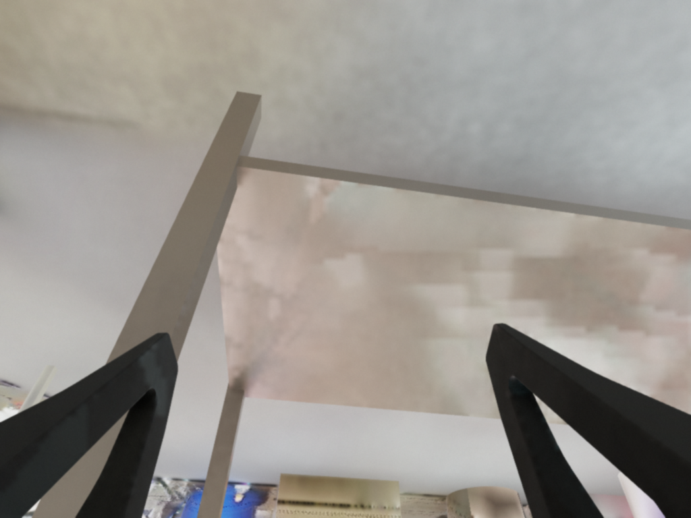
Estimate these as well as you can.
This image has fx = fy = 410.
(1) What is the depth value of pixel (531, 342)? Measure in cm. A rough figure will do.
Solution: The camera is 10 cm from pixel (531, 342).
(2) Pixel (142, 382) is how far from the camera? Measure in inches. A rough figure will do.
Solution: Depth: 4 in.
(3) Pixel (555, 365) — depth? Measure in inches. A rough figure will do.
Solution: About 3 in.
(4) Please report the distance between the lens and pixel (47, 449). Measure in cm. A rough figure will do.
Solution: 7 cm.
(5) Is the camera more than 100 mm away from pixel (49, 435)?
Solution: no
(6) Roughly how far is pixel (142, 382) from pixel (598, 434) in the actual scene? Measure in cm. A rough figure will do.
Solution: It comes to 9 cm.
